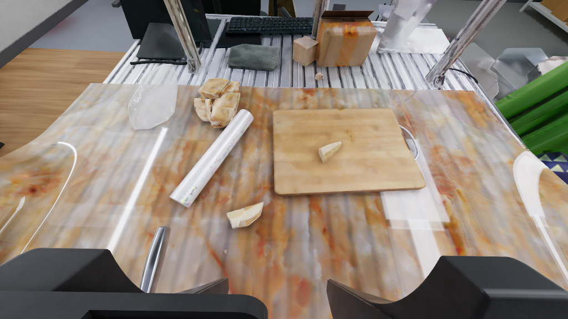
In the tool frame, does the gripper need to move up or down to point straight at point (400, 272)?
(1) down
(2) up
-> (1)
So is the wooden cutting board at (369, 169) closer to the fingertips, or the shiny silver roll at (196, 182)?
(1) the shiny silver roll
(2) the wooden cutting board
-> (1)
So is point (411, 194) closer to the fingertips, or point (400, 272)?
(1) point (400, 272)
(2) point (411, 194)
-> (1)
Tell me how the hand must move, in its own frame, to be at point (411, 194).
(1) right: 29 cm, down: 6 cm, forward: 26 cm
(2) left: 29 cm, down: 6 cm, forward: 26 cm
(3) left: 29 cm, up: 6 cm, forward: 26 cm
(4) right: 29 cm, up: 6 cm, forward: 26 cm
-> (1)
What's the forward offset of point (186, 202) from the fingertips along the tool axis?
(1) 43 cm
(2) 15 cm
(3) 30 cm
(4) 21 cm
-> (4)
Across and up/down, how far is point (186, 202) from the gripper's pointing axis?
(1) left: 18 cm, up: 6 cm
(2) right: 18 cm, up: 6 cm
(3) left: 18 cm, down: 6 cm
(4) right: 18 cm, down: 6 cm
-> (3)
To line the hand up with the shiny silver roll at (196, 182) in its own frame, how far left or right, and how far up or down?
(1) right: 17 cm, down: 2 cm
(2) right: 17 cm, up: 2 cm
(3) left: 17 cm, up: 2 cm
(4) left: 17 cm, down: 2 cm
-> (4)
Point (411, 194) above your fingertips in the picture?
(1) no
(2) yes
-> (2)
